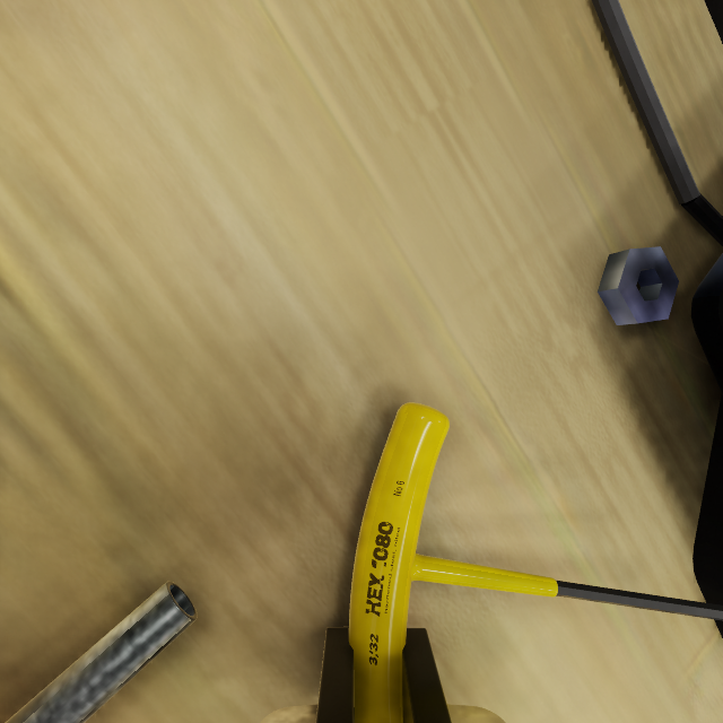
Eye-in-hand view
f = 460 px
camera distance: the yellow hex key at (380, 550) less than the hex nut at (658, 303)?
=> Yes
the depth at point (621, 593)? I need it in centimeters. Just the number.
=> 12
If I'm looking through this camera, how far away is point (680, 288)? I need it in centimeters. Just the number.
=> 17
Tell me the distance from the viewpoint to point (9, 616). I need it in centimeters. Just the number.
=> 10
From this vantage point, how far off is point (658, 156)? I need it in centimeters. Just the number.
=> 16
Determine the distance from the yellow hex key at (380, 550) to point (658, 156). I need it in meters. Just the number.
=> 0.16
